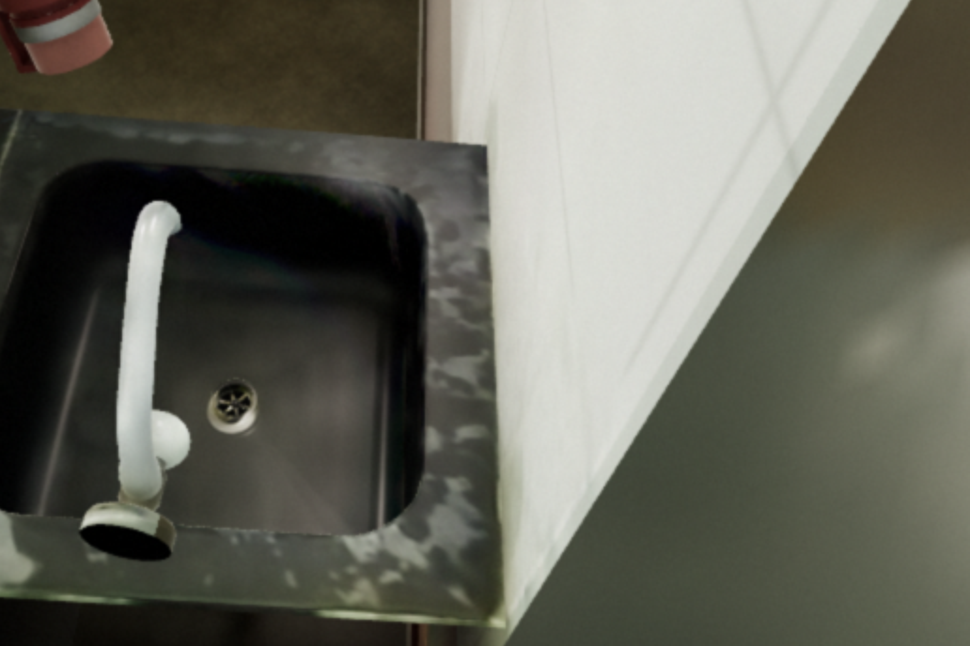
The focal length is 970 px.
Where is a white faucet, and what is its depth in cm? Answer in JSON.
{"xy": [130, 534], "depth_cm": 71.2}
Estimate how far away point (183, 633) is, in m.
1.643
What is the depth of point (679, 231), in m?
0.495
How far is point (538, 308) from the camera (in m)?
0.830
